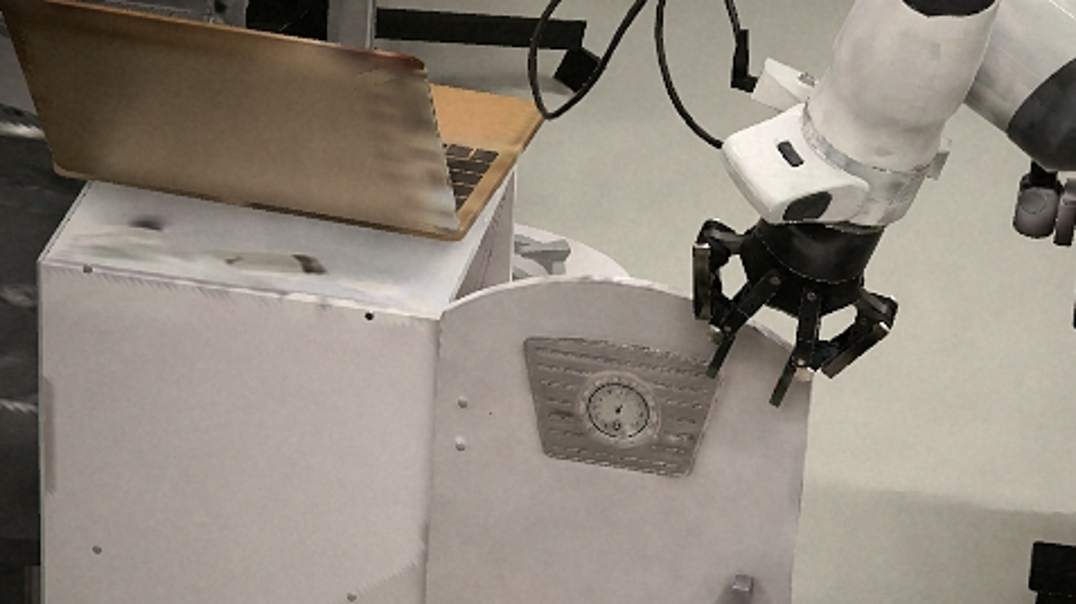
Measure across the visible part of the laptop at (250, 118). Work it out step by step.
Actual size ≈ 36.0 cm
Endpoints: (24, 80), (516, 163)
Size in the image = √((516 - 24)² + (163 - 80)²) = 499 px
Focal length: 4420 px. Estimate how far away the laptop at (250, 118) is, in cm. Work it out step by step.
Distance from the camera = focal length × actual size / size in the image = 4420 × 36.0 / 499 = 318.9 cm
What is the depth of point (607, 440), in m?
2.981
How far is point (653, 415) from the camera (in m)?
2.965
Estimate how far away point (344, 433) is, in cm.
302.4
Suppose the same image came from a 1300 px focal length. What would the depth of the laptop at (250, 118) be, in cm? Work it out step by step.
Distance from the camera = focal length × actual size / size in the image = 1300 × 36.0 / 499 = 93.8 cm
